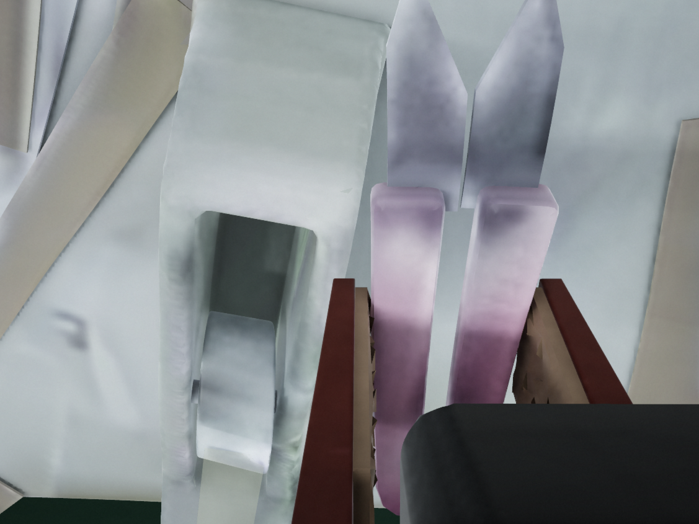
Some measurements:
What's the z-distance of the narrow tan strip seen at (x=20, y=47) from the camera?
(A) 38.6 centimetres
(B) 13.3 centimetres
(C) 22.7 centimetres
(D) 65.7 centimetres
C
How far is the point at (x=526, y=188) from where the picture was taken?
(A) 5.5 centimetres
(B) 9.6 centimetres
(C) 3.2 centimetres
B
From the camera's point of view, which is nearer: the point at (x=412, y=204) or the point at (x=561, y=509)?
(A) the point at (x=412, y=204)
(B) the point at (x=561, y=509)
B
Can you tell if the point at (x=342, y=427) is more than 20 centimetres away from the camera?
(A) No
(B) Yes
A
